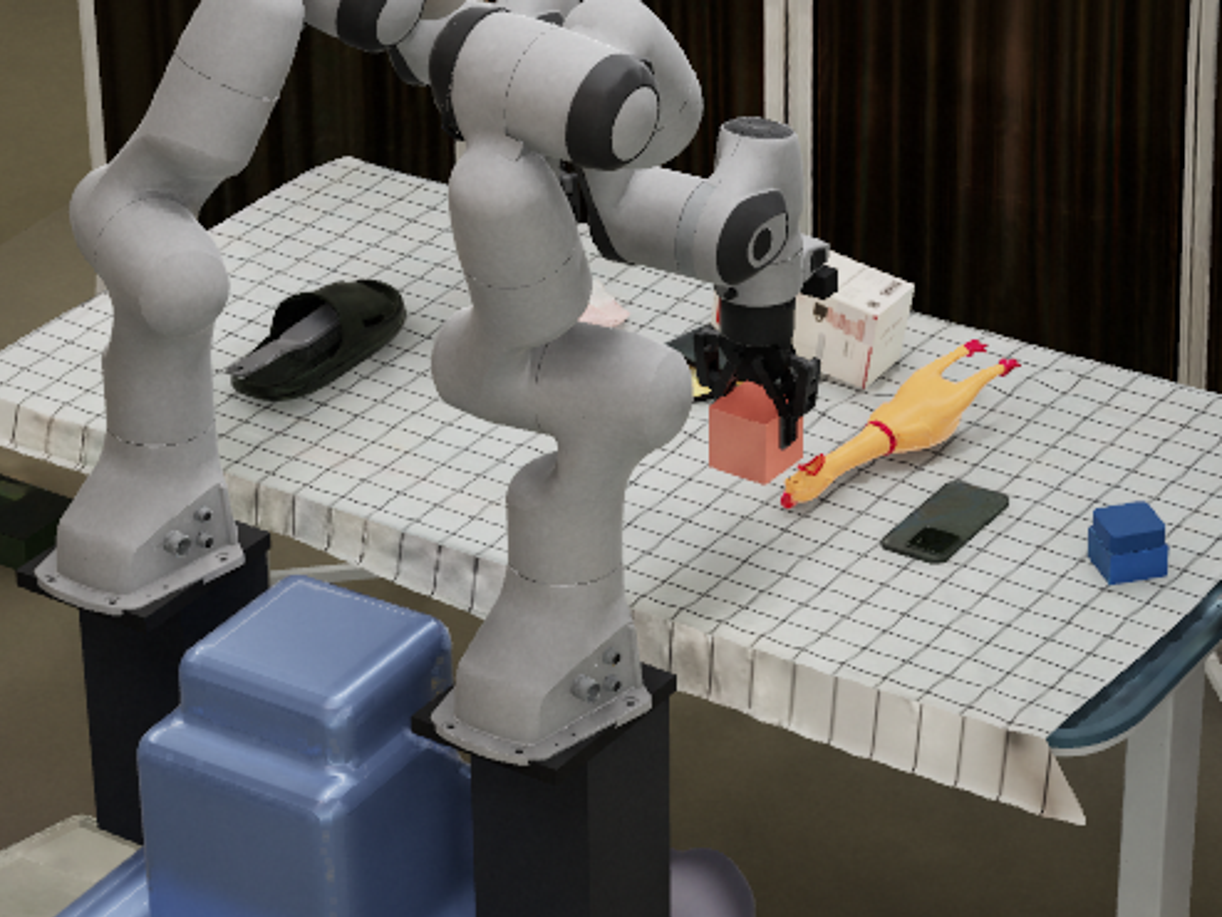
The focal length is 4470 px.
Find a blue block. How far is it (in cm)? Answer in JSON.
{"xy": [1129, 531], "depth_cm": 445.3}
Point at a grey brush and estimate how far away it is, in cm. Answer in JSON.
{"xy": [323, 335], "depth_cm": 490.9}
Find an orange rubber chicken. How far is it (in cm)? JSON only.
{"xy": [938, 402], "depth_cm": 468.9}
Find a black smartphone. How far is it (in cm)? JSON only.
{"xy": [943, 536], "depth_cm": 454.8}
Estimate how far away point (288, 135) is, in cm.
558.0
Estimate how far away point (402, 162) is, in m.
5.638
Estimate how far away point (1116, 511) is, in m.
4.486
